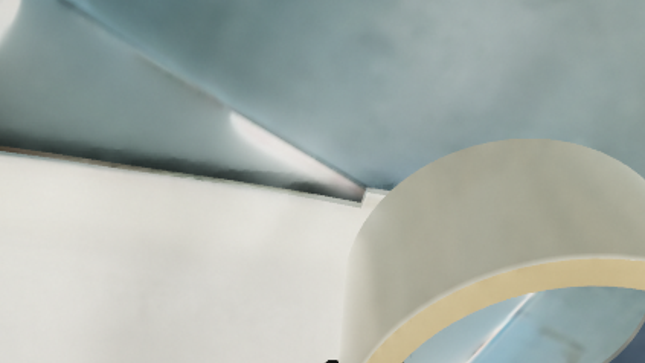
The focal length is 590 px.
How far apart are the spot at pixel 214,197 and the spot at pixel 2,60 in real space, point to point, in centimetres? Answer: approximately 9.7 cm
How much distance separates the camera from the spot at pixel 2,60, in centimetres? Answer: approximately 23.8 cm
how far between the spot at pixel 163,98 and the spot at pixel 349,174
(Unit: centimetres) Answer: approximately 8.1 cm
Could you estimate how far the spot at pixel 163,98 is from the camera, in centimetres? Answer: approximately 24.1 cm
